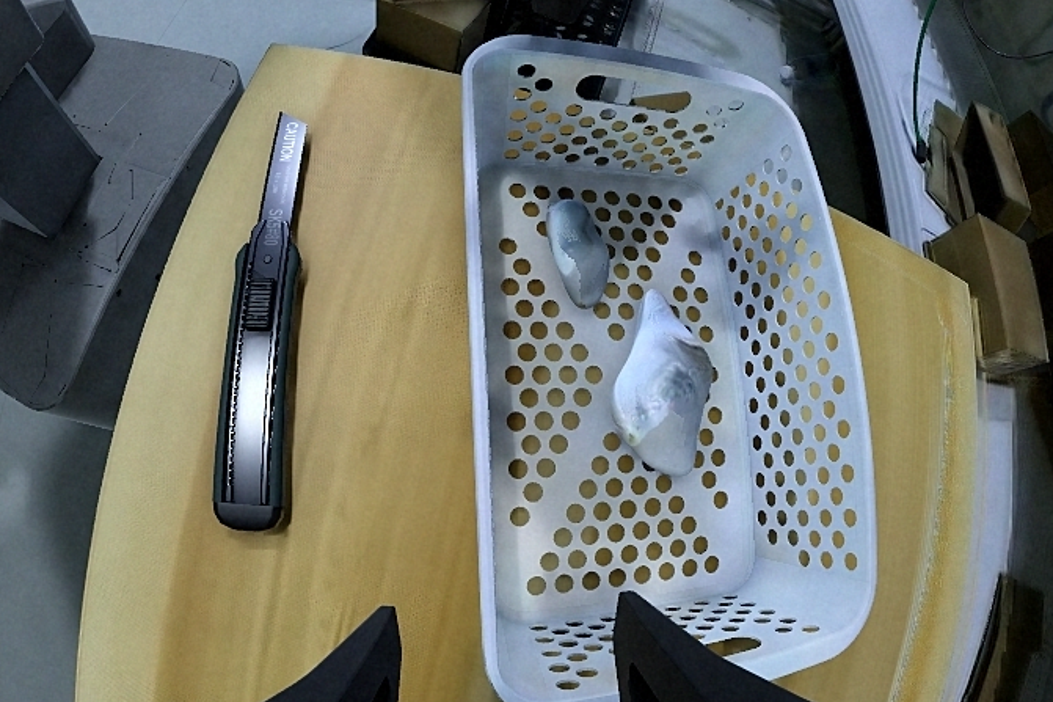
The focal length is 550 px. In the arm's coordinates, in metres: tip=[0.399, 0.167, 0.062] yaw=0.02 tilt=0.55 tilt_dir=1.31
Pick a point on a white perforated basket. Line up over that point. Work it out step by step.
White perforated basket: at (747, 142)
Going straight down, the gripper lands at: (444, 546)
Offset right in the image ≈ 0.165 m
Offset up in the image ≈ 0.208 m
Image right, in the arm's axes = (cos(yaw), sin(yaw)) = (cos(0.02), sin(0.02)) = (1.000, 0.020)
Image up, in the arm's axes = (-sin(yaw), cos(yaw)) = (-0.020, 1.000)
Move = offset right × image right + offset up × image up = 0.165 × (1.000, 0.020) + 0.208 × (-0.020, 1.000) = (0.161, 0.211) m
New position = tip + move = (0.399, 0.167) + (0.161, 0.211) = (0.560, 0.378) m
Length of the move = √(0.161² + 0.211²) = 0.265 m
Lined up already (within 0.02 m)? 0.265 ≥ 0.02, so no
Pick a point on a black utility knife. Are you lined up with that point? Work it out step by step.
Black utility knife: at (262, 336)
Going straight down, the gripper lands at: (444, 546)
Offset right in the image ≈ -0.089 m
Offset up in the image ≈ 0.100 m
Image right, in the arm's axes = (cos(yaw), sin(yaw)) = (cos(0.02), sin(0.02)) = (1.000, 0.020)
Image up, in the arm's axes = (-sin(yaw), cos(yaw)) = (-0.020, 1.000)
Move = offset right × image right + offset up × image up = -0.089 × (1.000, 0.020) + 0.100 × (-0.020, 1.000) = (-0.091, 0.098) m
New position = tip + move = (0.399, 0.167) + (-0.091, 0.098) = (0.308, 0.265) m
Length of the move = √((-0.091)² + 0.098²) = 0.134 m
Lined up (within 0.02 m)? 0.134 ≥ 0.02, so no
